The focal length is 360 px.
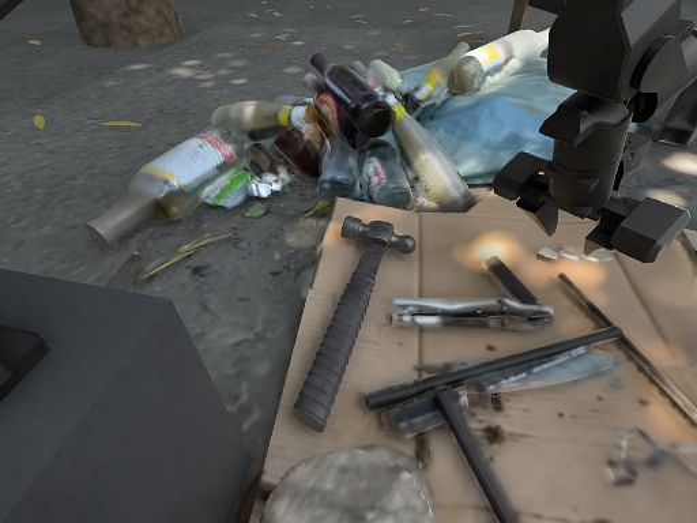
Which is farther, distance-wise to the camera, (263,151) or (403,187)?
(263,151)

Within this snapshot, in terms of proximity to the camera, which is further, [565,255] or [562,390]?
[565,255]

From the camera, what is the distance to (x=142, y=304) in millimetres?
193

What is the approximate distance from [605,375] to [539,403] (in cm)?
8.9

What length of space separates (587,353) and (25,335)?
497 mm

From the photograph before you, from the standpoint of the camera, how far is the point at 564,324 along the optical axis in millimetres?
453

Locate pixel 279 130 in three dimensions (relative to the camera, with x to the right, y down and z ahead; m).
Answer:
(-0.128, -0.245, 0.677)

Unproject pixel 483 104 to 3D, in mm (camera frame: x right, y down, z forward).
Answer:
(261, -303, 699)

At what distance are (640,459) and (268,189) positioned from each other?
650 millimetres

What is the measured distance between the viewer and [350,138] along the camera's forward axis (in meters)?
0.668

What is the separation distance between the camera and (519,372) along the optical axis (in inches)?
15.74

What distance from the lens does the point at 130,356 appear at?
17.1cm

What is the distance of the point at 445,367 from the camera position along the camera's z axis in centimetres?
41.5

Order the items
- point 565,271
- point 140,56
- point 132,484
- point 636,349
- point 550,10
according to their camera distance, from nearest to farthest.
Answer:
1. point 132,484
2. point 636,349
3. point 565,271
4. point 550,10
5. point 140,56

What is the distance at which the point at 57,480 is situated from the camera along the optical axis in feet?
0.466

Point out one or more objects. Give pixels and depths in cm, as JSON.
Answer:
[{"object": "crumpled plastic litter", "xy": [238, 184], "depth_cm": 69.9}, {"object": "blue-grey blade", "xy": [558, 367], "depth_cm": 40.5}, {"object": "empty bottles", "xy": [347, 98], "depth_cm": 63.3}, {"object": "dark grey hammer", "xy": [320, 390], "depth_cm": 35.3}, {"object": "silver locking pliers", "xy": [406, 308], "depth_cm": 45.5}, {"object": "clear bottle", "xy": [376, 169], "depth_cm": 66.2}]

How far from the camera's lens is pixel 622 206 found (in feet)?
1.220

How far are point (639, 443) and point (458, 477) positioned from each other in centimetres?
18.2
